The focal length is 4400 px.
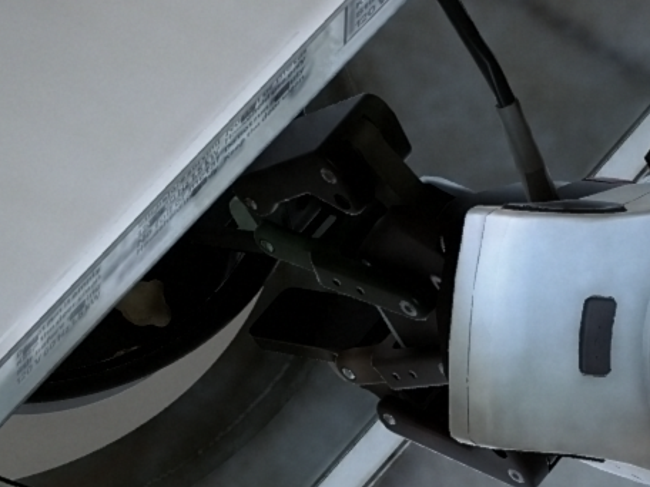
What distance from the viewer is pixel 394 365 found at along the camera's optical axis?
1.298 metres

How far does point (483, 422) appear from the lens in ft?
3.776

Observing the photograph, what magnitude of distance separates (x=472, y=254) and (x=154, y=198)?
89 millimetres

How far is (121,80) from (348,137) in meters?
0.123

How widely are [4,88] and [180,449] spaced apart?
0.854ft

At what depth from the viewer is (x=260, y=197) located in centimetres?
128.2

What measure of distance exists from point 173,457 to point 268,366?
4.5cm

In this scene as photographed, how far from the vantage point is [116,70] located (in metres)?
1.142

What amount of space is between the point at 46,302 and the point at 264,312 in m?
0.266

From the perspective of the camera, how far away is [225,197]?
1.336 meters

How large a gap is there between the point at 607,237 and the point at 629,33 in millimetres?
296

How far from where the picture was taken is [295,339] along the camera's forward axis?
4.409ft

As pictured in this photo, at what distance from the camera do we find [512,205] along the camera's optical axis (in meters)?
1.161

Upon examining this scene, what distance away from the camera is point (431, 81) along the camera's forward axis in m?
1.453

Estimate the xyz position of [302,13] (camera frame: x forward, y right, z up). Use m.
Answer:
(1.153, -0.006, 0.060)

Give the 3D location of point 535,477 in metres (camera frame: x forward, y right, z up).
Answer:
(1.306, 0.062, -0.070)

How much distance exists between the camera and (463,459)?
4.338 ft

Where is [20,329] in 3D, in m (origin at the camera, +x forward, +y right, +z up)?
(1.099, -0.076, -0.022)
